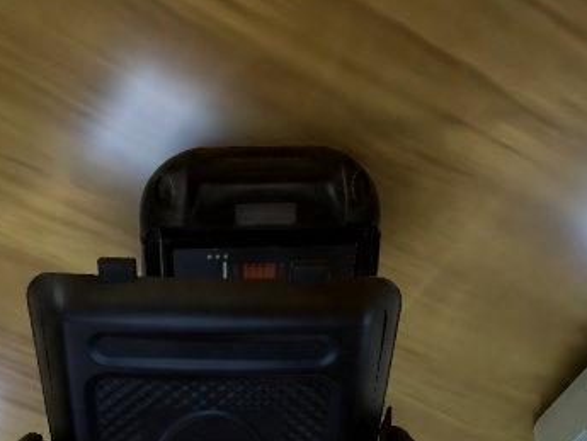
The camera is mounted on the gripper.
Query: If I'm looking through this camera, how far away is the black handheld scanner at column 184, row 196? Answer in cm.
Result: Roughly 12.0 centimetres.
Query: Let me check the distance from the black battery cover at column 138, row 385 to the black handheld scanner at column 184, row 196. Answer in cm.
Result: roughly 5.1 centimetres
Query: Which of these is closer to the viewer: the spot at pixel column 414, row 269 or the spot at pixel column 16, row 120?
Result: The spot at pixel column 16, row 120 is closer to the camera.
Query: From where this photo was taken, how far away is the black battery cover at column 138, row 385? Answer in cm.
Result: The camera is 8.1 centimetres from the black battery cover at column 138, row 385.
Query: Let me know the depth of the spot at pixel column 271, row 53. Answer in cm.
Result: It's 12.9 centimetres away.
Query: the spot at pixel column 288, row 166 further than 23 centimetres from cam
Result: No.
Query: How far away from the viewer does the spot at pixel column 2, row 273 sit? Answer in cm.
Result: Somewhere near 14.9 centimetres.
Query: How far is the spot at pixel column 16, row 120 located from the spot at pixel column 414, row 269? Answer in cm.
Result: That's roughly 13.4 centimetres.
